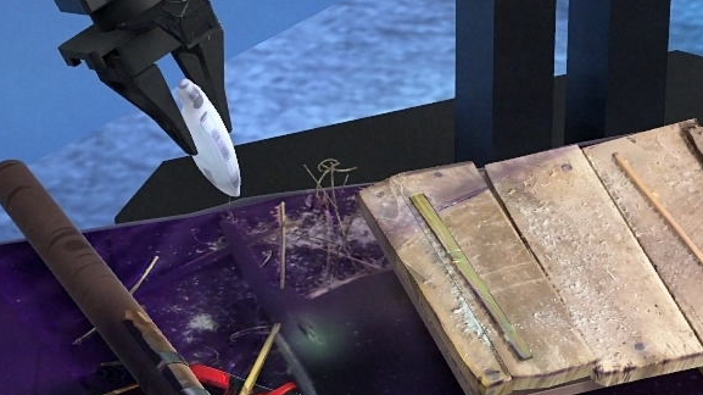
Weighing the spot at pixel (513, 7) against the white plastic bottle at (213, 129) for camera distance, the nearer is the white plastic bottle at (213, 129).
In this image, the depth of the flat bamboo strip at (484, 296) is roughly 7.3 ft.
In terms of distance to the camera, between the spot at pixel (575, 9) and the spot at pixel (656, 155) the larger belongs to the spot at pixel (575, 9).
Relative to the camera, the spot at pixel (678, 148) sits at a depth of 7.8 ft.
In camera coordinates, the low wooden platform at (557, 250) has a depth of 7.5 ft.
